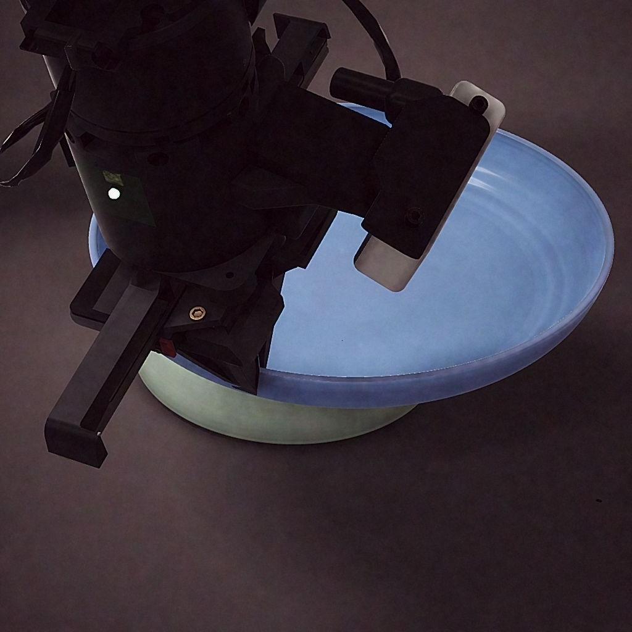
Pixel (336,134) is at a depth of 52.8 centimeters.
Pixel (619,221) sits 90.4 centimeters from the camera.
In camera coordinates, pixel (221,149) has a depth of 51.5 centimeters.
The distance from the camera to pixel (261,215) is 54.7 centimeters.
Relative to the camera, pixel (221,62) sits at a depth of 49.1 centimeters.
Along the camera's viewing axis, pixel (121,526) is 72.4 centimeters out.
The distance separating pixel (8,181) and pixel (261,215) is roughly 8.2 centimeters.
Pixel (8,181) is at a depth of 49.8 centimeters.
